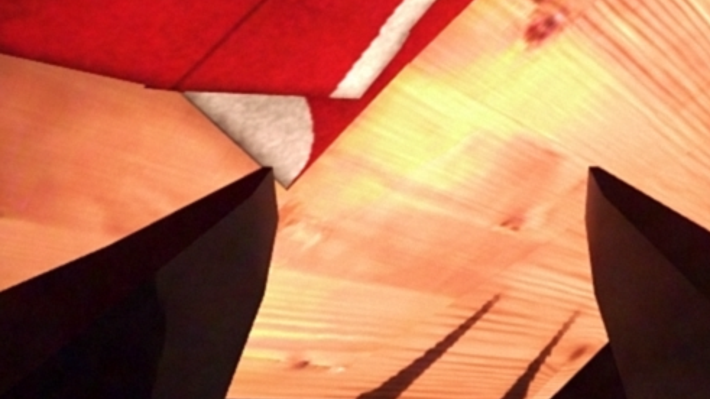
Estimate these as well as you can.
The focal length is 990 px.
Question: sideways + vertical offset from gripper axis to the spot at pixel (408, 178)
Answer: 17 millimetres left, 138 millimetres down

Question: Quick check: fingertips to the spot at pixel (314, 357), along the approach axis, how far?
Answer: ~198 millimetres

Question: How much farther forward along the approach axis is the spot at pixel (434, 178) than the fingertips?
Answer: ~205 millimetres

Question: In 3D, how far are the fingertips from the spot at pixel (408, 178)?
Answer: ~240 millimetres

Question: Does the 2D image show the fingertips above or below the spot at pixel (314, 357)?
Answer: above

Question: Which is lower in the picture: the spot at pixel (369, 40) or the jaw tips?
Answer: the jaw tips

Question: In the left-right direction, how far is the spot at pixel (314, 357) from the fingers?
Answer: 62 millimetres left

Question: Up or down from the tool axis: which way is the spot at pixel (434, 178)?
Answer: down

